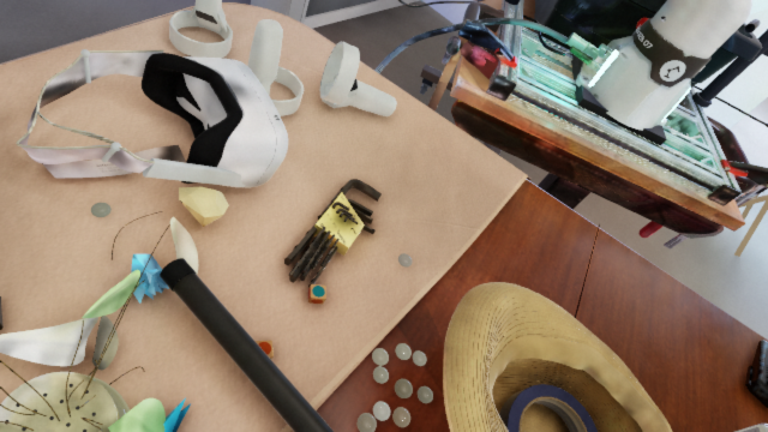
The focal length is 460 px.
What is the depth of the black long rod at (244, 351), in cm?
39.7
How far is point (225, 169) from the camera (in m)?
0.518
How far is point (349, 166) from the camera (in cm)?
68.0
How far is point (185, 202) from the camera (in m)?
0.498
